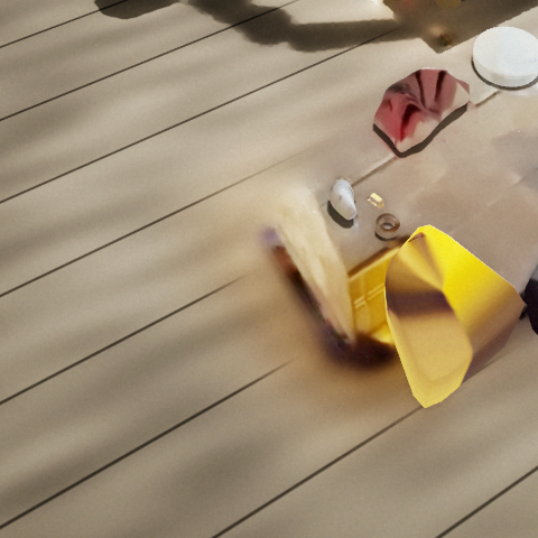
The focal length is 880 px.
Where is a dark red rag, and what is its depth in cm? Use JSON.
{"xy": [432, 101], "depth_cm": 180.6}
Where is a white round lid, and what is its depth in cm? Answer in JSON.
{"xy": [513, 66], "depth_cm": 189.4}
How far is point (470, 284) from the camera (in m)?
1.497
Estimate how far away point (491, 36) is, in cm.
194.0
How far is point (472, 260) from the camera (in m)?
1.523
